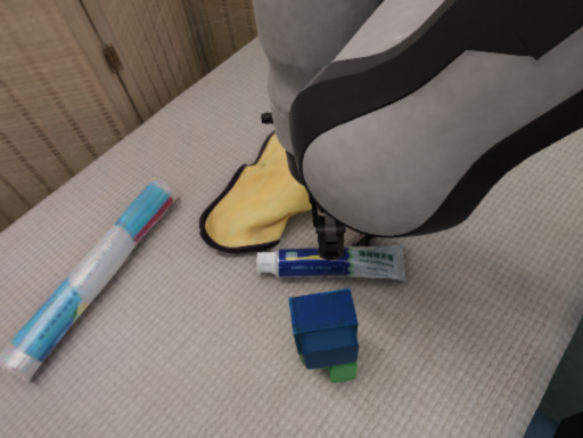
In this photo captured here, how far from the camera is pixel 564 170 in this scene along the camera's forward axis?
2.101 ft

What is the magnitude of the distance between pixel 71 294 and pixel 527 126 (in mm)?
558

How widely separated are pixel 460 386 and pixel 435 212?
1.217 feet

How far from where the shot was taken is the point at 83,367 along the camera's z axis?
53.5cm

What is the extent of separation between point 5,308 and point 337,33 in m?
0.592

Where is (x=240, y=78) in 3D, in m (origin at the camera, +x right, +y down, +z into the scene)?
(-0.099, -0.275, 0.832)

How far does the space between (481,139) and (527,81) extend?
26 millimetres

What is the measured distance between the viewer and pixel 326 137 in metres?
0.185

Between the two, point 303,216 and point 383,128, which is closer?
point 383,128

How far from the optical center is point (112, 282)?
0.601 meters

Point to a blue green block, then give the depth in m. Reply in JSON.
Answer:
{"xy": [335, 345], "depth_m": 0.398}

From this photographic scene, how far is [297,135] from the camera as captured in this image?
0.202 meters

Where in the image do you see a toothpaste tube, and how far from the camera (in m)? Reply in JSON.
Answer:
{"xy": [292, 267], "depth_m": 0.555}

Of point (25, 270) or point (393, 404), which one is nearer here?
point (393, 404)

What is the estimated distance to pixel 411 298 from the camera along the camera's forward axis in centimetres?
54.8

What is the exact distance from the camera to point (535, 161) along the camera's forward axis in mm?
655

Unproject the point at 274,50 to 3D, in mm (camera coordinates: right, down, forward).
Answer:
(-11, -108, 273)

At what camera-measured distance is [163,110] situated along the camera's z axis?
80.0cm
